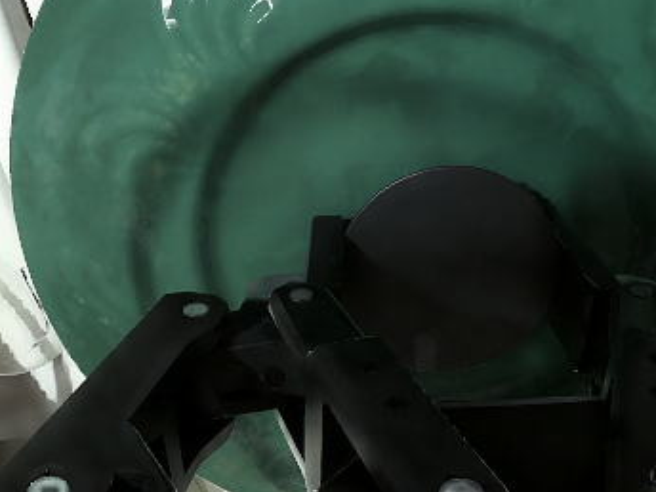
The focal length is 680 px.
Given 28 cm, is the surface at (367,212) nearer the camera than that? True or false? True
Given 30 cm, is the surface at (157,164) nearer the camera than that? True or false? True
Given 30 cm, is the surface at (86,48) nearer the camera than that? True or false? True
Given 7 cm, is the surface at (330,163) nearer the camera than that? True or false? False
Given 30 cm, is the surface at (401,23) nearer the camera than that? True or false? True
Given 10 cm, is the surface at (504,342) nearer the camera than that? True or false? False
